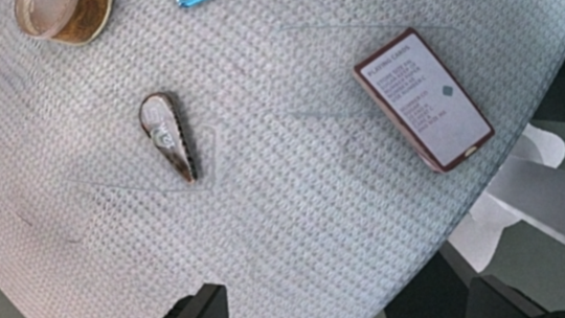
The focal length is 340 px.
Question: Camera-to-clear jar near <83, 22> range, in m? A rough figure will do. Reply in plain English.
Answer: Looks like 0.25 metres.

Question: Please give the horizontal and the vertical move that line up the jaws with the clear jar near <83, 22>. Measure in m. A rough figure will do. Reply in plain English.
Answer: 0.22 metres to the left and 0.16 metres up, then it's aligned.

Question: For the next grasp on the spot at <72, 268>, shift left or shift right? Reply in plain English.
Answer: Going by the photo, left.

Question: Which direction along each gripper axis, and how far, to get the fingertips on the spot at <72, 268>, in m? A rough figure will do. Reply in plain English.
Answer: The TCP reaches the spot at <72, 268> after a tool-frame translation of 0.29 metres to the left, 0.09 metres down and 0.20 metres forward.

